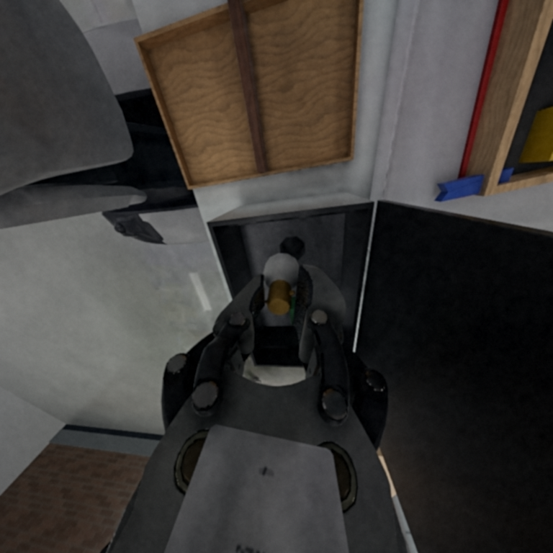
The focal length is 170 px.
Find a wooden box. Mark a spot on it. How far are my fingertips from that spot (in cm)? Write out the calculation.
Where the fingertips would meet: pixel (281, 277), depth ≈ 13.3 cm
Wooden box: pixel (286, 103), depth ≈ 16.0 cm
Ahead = object depth - fingertip depth = 16.0 - 13.3 = 2.7 cm
Right of the fingertips ≈ 0.6 cm
Down from the fingertips ≈ -16.7 cm
Distance = √(ahead² + right² + down²) = √(2.7² + 0.6² + (-16.7)²) = 16.9 cm
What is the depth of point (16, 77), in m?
0.111
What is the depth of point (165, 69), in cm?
15.8
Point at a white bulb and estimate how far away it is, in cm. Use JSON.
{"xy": [285, 273], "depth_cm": 12.2}
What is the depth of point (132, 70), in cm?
44.7
